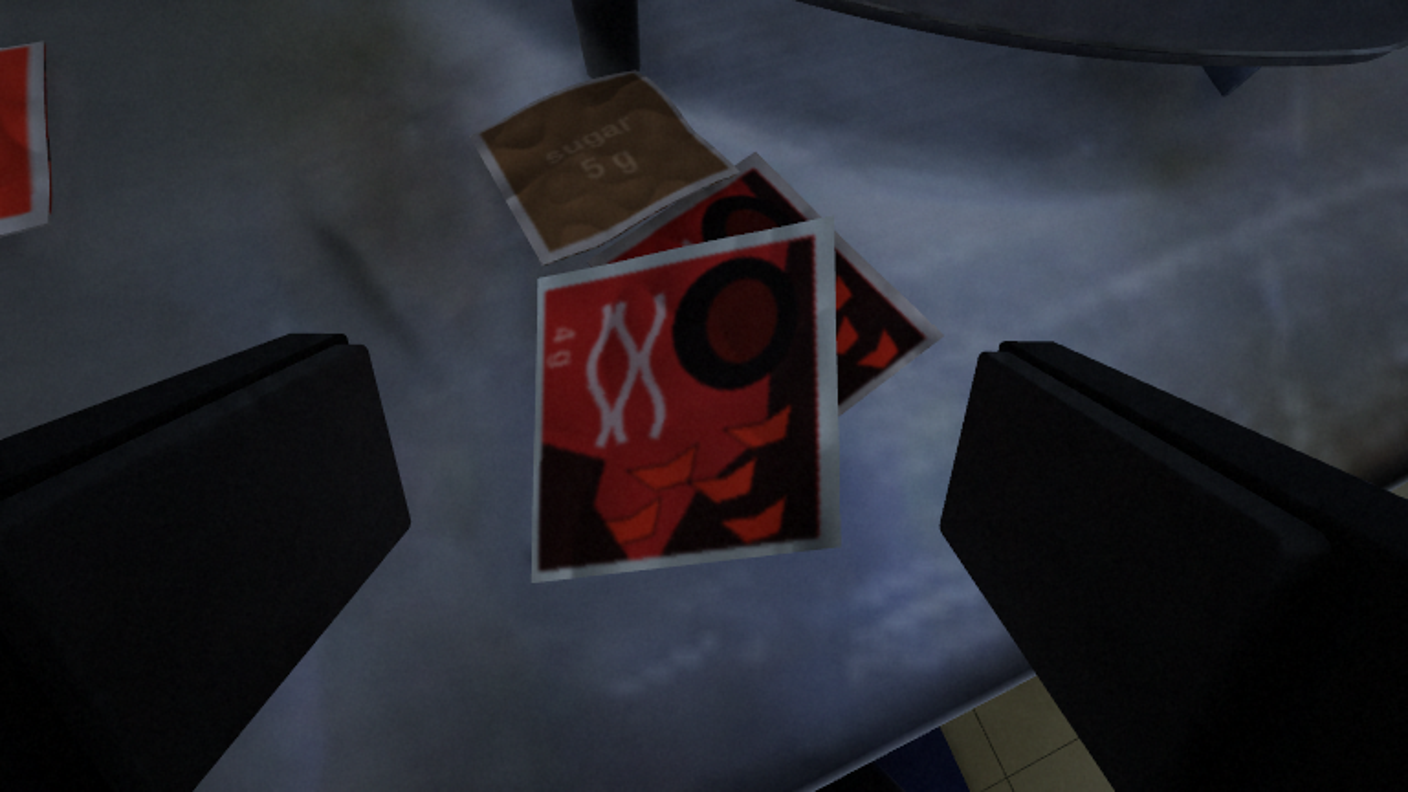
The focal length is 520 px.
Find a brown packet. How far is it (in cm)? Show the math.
Location: (554, 143)
Edges: (508, 204), (681, 114)
Size in pixels = √((681 − 508)² + (204 − 114)²) = 195 px
Physical size ≈ 4.4 cm
Depth = focal length × physical size ÷ size in pixels = 520 × 4.4 ÷ 195 = 11.7 cm
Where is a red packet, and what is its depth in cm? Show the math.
Location: (708, 428)
Edges: (679, 247), (687, 564)
Size in pixels = √((687 − 679)² + (564 − 247)²) = 317 px
Physical size ≈ 6.2 cm
Depth = focal length × physical size ÷ size in pixels = 520 × 6.2 ÷ 317 = 10.2 cm
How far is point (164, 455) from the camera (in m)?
0.039
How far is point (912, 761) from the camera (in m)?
0.745
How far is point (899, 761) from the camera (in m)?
0.744
